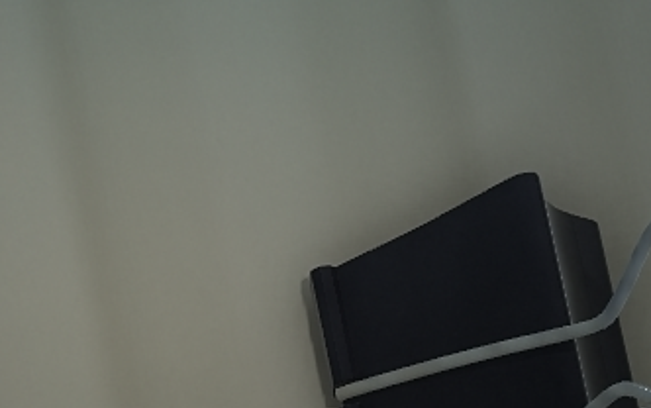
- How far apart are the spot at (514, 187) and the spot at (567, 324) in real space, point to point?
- 16mm
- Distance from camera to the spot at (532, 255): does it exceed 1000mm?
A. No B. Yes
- A. No
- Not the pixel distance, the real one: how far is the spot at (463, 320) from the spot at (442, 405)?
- 9mm
